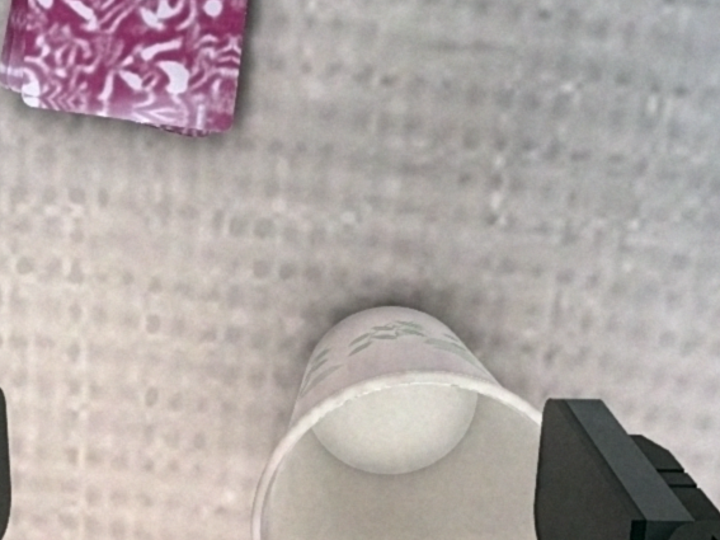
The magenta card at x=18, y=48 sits 28 centimetres from the camera.
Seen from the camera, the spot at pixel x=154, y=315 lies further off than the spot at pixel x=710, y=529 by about 19 centimetres.
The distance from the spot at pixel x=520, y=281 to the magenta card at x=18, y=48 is 15 centimetres.
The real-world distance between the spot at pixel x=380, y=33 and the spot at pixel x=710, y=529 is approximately 20 centimetres.
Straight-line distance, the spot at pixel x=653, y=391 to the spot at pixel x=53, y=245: 18 centimetres.
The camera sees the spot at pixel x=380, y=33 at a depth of 29 centimetres.
